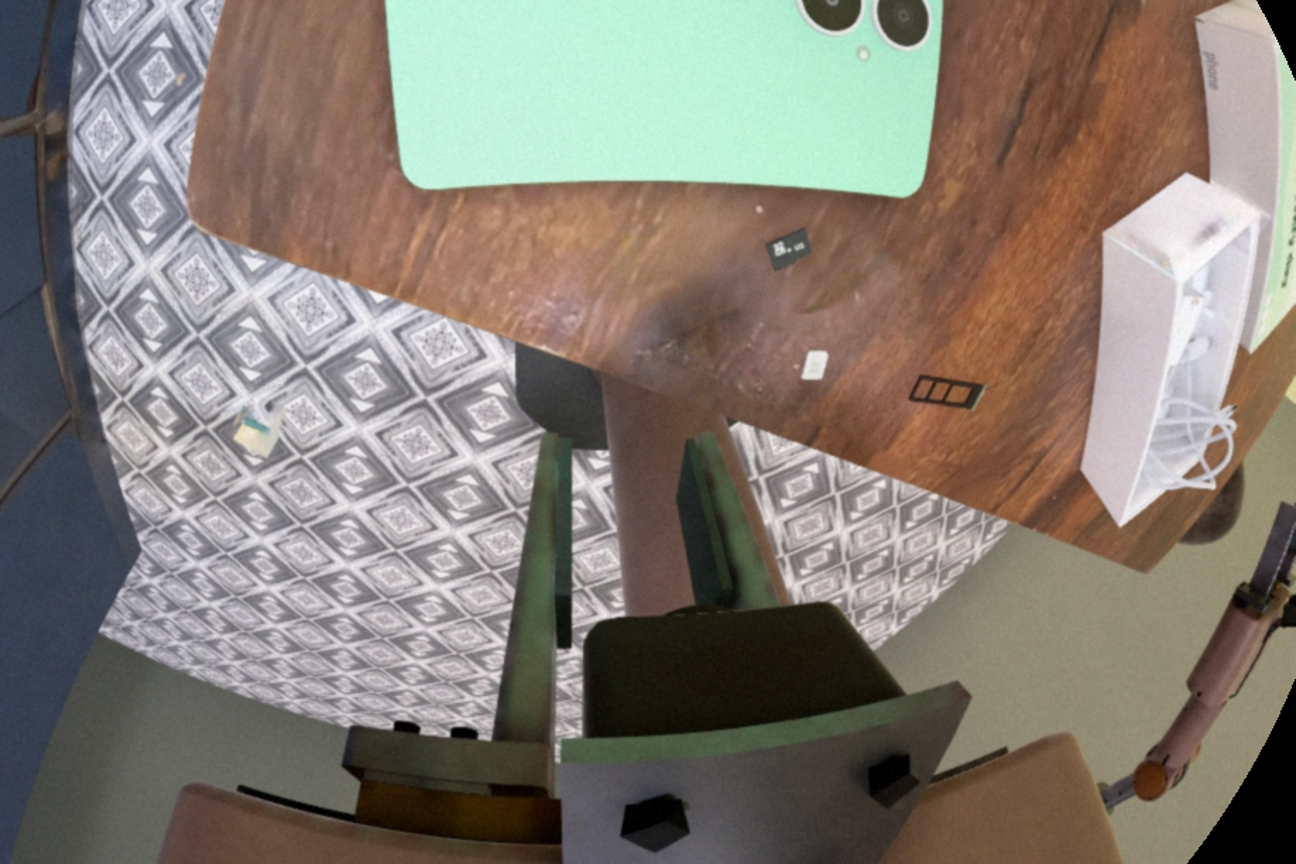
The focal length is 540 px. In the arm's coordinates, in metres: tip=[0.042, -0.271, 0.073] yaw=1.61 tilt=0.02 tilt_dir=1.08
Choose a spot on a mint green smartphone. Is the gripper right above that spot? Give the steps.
Mint green smartphone: pixel (559, 55)
Going straight down, the gripper lands at: (606, 330)
Gap right in the image ≈ -0.015 m
Gap up in the image ≈ 0.091 m
Image right, in the arm's axes = (cos(yaw), sin(yaw)) = (cos(1.61), sin(1.61)) = (-0.039, 0.999)
Image up, in the arm's axes = (-sin(yaw), cos(yaw)) = (-0.999, -0.039)
Move = gap right · image right + gap up · image up = -0.015 · (-0.039, 0.999) + 0.091 · (-0.999, -0.039) = (-0.090, -0.019) m
New position = tip + move = (0.042, -0.271) + (-0.090, -0.019) = (-0.048, -0.290) m
Length of the move = √((-0.090)² + (-0.019)²) = 0.092 m
Lined up (within 0.02 m)? 0.092 ≥ 0.02, so no
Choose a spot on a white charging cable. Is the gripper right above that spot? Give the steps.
White charging cable: pixel (1169, 435)
Going straight down, the gripper lands at: (606, 330)
Gap right in the image ≈ 0.382 m
Gap up in the image ≈ -0.051 m
Image right, in the arm's axes = (cos(yaw), sin(yaw)) = (cos(1.61), sin(1.61)) = (-0.039, 0.999)
Image up, in the arm's axes = (-sin(yaw), cos(yaw)) = (-0.999, -0.039)
Move = gap right · image right + gap up · image up = 0.382 · (-0.039, 0.999) + (-0.051) · (-0.999, -0.039) = (0.036, 0.384) m
New position = tip + move = (0.042, -0.271) + (0.036, 0.384) = (0.078, 0.113) m
Length of the move = √(0.036² + 0.384²) = 0.386 m
Lined up (within 0.02 m)? 0.386 ≥ 0.02, so no
